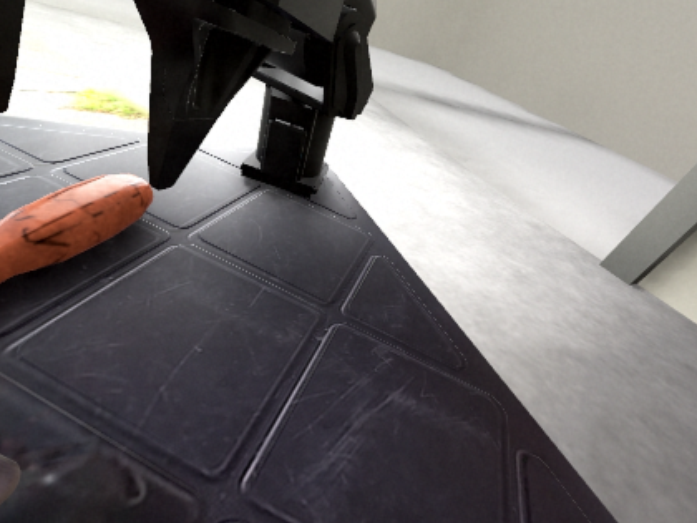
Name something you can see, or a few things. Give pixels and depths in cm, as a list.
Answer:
- orange screwdriver (43, 228): 14.6 cm

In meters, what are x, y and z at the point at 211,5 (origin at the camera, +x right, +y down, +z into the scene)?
(-0.036, -0.066, 0.093)

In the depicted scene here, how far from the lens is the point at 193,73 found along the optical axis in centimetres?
11.6

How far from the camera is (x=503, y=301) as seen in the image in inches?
62.64

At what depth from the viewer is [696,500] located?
0.978 m

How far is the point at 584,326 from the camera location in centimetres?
160.0

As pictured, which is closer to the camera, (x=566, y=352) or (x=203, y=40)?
(x=203, y=40)

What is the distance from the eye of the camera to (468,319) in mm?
1395

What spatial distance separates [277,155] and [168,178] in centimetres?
12.7

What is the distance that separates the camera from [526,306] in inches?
63.37

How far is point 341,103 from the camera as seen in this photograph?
24.4 centimetres

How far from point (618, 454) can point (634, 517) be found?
7.42 inches

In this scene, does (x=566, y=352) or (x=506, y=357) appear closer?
(x=506, y=357)

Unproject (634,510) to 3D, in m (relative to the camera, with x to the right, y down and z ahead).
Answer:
(0.736, 0.645, 0.894)

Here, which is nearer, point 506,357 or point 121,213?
point 121,213

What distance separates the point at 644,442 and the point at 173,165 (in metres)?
1.519

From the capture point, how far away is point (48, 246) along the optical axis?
0.147 metres

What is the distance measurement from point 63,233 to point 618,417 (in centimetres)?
153.3
